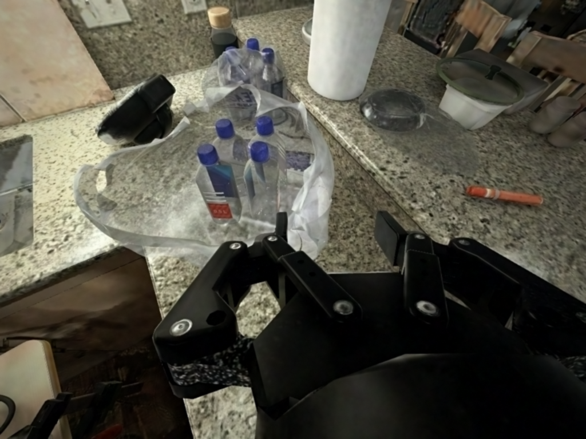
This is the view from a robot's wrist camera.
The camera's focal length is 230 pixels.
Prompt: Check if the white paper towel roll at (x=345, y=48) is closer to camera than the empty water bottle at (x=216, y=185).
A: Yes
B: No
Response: B

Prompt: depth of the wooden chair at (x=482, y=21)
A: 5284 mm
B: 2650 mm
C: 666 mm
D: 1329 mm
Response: C

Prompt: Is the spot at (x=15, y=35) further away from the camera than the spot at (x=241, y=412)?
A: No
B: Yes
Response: B

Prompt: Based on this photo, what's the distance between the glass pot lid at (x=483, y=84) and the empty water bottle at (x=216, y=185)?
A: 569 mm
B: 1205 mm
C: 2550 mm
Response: A

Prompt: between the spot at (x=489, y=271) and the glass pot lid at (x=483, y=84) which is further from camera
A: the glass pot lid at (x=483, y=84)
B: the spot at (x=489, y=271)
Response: A

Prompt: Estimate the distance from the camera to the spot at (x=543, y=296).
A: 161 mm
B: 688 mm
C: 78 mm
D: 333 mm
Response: C

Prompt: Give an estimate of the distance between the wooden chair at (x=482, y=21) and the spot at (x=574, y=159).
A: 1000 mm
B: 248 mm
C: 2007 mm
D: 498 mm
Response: D

